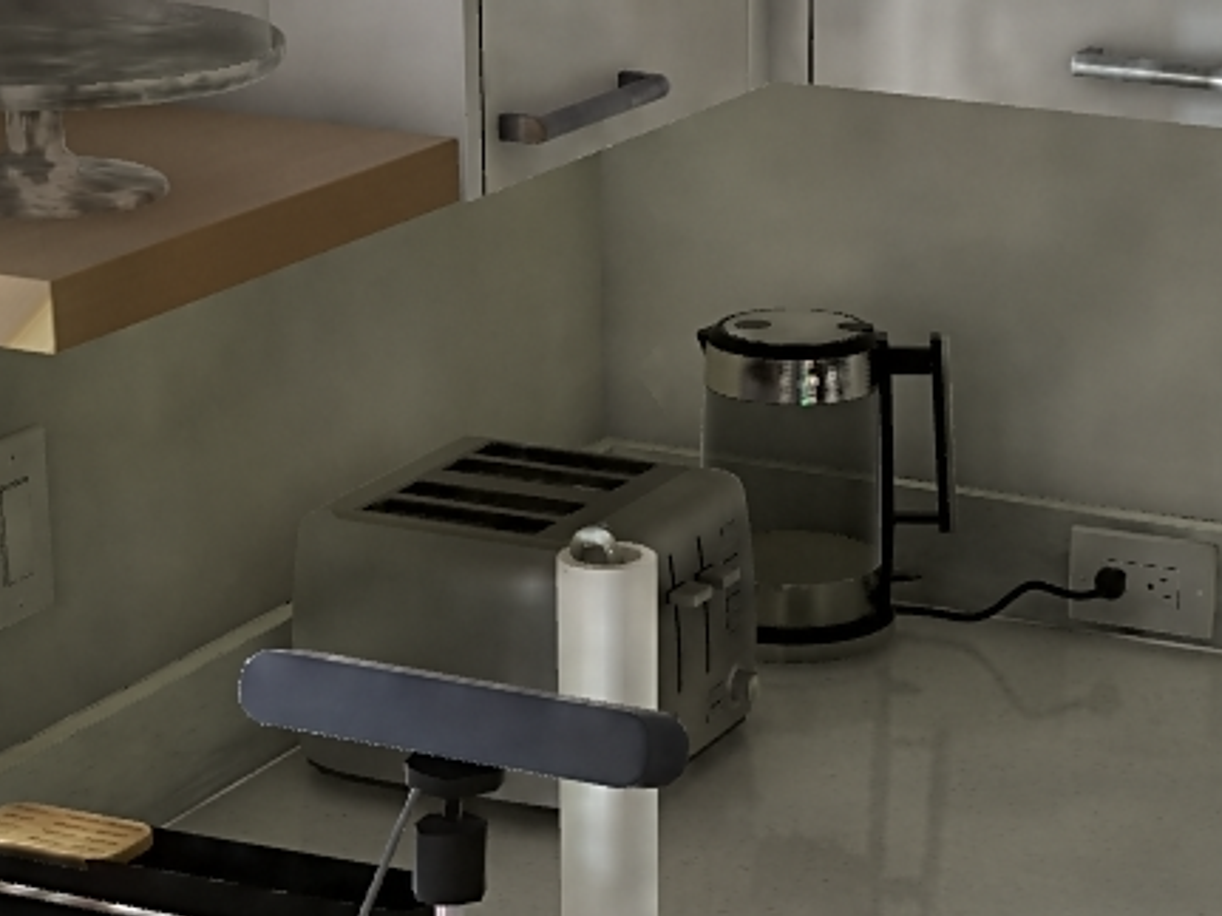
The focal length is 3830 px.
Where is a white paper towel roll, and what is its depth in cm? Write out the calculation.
Position in the image: (625, 883)
Endpoints: (562, 890), (657, 890)
Span in the image = 657 − 562 = 95 px
True span ≈ 5.9 cm
Distance = focal length × true span ÷ span in the image = 3830 × 5.9 ÷ 95 = 237.9 cm
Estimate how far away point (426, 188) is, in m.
2.282
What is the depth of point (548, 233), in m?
3.123
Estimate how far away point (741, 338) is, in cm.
299.0
